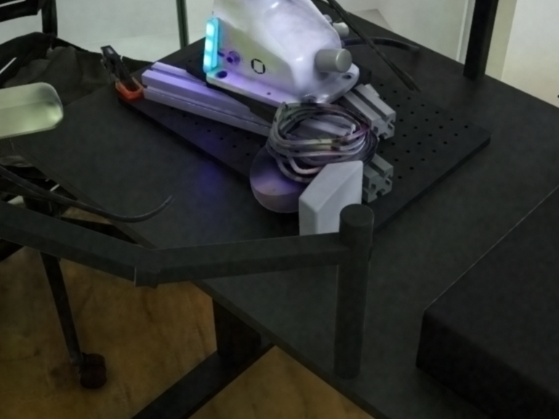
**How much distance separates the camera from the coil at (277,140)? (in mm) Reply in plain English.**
The range from the camera to the coil at (277,140) is 1013 mm.

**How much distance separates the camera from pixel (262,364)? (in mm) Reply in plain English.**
The range from the camera to pixel (262,364) is 1817 mm.

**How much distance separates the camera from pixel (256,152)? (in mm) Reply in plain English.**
The range from the camera to pixel (256,152) is 1135 mm.

